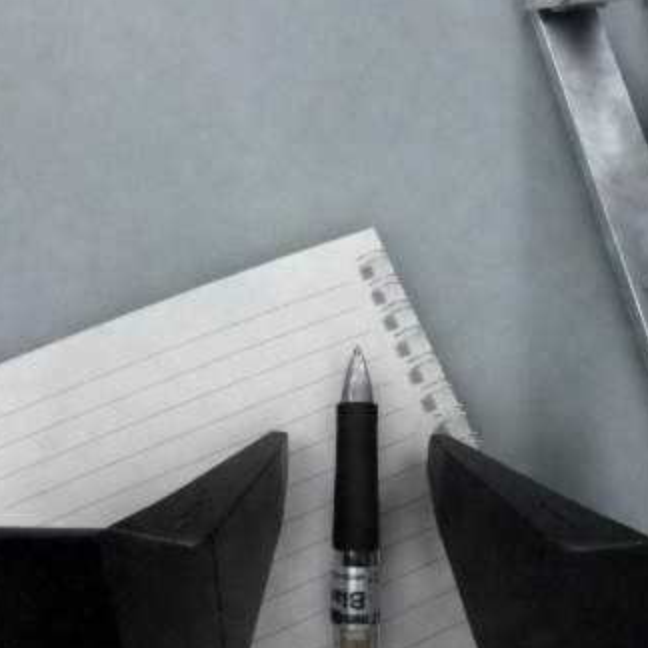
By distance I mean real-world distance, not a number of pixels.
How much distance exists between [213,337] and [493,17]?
156 millimetres

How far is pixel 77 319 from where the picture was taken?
0.142 metres

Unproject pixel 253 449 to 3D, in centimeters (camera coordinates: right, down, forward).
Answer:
(-1.4, 2.8, 8.9)

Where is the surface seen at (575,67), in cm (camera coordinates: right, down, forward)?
(8.6, -8.0, 16.6)

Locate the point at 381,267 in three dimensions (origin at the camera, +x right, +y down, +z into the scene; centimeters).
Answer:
(1.8, -1.2, 13.6)

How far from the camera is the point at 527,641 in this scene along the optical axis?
5.5 centimetres

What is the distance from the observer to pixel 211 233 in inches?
6.00

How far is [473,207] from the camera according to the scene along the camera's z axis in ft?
0.505

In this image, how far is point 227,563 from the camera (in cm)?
5.9

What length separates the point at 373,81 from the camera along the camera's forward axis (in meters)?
0.174

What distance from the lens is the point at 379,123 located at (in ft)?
0.548

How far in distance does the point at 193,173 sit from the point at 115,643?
14.8cm

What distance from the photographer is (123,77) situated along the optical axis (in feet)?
0.579

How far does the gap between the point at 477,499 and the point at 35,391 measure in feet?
0.383

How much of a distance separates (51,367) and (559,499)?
12.7 cm

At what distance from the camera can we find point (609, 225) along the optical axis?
14.3 cm

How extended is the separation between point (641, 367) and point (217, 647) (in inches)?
5.47
